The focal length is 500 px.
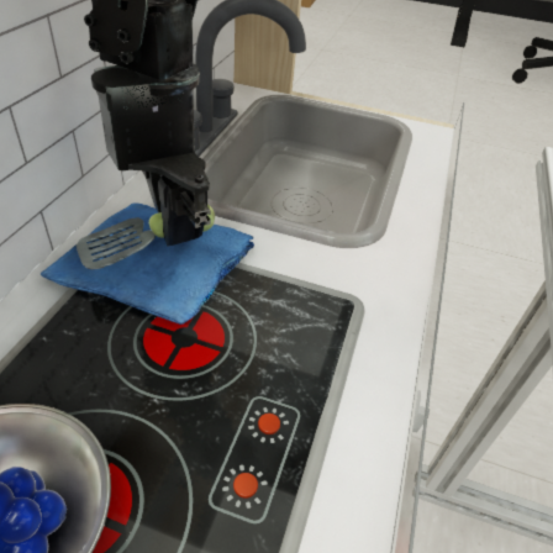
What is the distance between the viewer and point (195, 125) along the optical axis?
0.453 meters

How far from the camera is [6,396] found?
26.7cm

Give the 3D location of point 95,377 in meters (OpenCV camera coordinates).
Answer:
(-0.104, 0.058, 0.281)

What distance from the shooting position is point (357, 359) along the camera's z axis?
1.023 ft

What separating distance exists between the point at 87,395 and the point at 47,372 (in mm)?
30

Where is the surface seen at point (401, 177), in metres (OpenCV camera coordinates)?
(0.119, -0.094, 0.476)

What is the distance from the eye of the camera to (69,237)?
1.234ft

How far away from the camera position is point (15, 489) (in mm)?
202

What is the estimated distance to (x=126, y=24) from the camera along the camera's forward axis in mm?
242

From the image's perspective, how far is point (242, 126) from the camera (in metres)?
0.520

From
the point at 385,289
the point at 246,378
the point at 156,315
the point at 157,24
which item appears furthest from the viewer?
the point at 385,289

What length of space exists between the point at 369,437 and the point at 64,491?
0.157 metres

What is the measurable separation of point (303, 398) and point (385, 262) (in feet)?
0.482

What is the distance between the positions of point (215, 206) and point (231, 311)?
116mm

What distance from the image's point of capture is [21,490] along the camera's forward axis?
0.204m

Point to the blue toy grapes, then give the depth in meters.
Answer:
[25,514], 0.194 meters

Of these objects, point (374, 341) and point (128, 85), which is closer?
point (128, 85)

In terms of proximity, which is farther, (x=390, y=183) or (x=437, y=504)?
(x=437, y=504)
